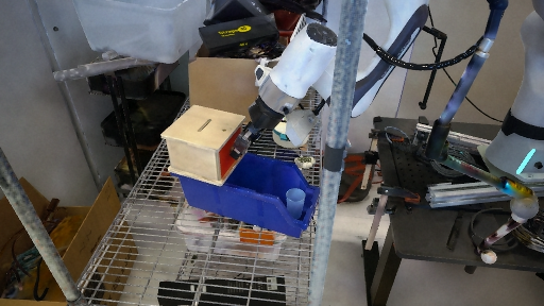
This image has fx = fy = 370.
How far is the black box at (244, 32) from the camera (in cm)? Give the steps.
Actual size ≈ 27.0 cm
Opposite edges: (203, 42), (274, 26)
Size in pixels = √((274 - 203)² + (42 - 26)²) = 73 px
Distance from the camera = focal length × actual size / size in pixels = 370 × 27.0 / 73 = 136.8 cm
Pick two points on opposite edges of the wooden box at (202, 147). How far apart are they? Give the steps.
Actual size ≈ 18.4 cm
Opposite edges: (195, 179), (211, 108)
Size in pixels = √((211 - 195)² + (179 - 108)²) = 73 px
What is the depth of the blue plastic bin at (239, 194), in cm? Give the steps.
Actual size ≈ 17.7 cm
Opposite edges: (234, 219), (254, 154)
Size in pixels = √((254 - 234)² + (219 - 154)²) = 68 px
Distance from the camera = focal length × actual size / size in pixels = 370 × 17.7 / 68 = 96.3 cm
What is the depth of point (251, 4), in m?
1.524
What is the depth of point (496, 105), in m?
1.926
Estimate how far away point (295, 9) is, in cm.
156.9
